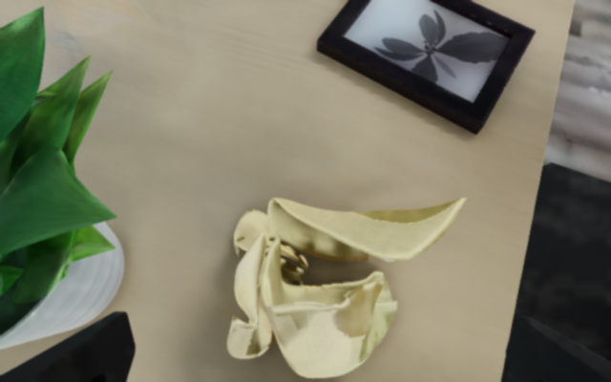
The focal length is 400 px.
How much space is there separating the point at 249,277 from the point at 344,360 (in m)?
0.065

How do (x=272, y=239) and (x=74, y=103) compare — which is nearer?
(x=74, y=103)

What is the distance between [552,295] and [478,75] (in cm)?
63.2

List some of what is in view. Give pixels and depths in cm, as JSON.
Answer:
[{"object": "yellow cloth", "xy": [349, 329], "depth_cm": 18.7}]

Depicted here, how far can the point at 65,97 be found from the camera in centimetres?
20.2

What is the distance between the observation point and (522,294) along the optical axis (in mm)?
775

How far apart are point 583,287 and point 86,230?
0.898 meters

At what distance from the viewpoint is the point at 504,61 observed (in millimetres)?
331

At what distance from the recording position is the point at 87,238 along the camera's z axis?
0.599ft

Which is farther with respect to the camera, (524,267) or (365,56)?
(524,267)

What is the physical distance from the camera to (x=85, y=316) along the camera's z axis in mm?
245

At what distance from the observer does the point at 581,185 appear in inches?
33.80

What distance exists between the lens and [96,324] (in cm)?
9.3

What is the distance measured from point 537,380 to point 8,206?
0.189 metres

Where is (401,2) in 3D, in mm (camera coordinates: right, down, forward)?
(86, -170, 358)

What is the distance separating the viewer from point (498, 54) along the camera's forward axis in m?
0.339

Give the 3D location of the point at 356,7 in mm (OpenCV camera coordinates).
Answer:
(45, -161, 349)

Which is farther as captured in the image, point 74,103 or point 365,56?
point 365,56
